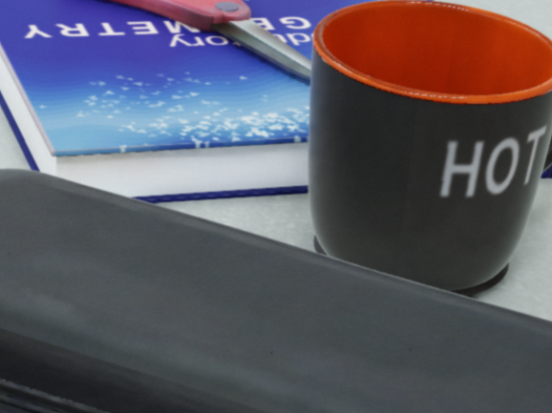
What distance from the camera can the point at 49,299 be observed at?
58.3 cm

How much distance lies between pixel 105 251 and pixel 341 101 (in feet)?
0.390

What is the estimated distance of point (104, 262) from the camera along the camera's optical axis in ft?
1.986

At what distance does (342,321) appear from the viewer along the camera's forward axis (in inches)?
23.07

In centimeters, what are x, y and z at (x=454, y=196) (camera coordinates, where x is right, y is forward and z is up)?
(6.0, 69.2, 0.3)

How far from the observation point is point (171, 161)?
76.7cm

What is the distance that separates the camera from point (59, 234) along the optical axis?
0.619 metres

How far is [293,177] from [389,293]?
187 millimetres

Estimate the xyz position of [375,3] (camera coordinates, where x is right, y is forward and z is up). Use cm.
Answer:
(3.6, 74.4, 7.4)

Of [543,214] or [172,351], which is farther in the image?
[543,214]

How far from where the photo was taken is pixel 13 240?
0.613m

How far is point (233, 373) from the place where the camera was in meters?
0.557

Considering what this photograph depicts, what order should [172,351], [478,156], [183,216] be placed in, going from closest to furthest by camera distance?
[172,351], [183,216], [478,156]

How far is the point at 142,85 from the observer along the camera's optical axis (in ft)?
2.645

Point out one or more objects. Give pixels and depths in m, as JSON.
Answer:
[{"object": "red handled scissors", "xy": [214, 8], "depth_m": 0.863}]

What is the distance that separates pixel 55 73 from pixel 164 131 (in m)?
0.063

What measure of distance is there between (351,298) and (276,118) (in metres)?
0.201

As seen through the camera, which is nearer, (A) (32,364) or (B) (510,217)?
(A) (32,364)
